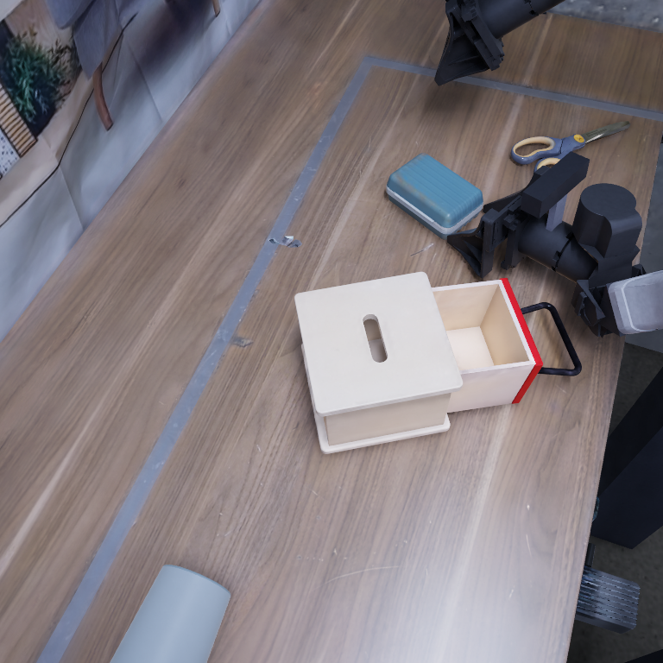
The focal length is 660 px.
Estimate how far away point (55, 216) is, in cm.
86.5
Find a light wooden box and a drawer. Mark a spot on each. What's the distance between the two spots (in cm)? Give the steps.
Light wooden box: at (375, 331), depth: about 79.4 cm
Drawer: at (467, 315), depth: about 79.3 cm
Offset across the image: about 11.1 cm
Depth offset = 79.4 - 79.3 = 0.1 cm
Distance = sqrt(offset across the image^2 + depth offset^2) = sqrt(11.1^2 + 0.1^2) = 11.1 cm
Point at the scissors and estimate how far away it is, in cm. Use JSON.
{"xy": [569, 145], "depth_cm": 97.5}
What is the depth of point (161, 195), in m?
0.972
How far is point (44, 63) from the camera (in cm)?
74.3
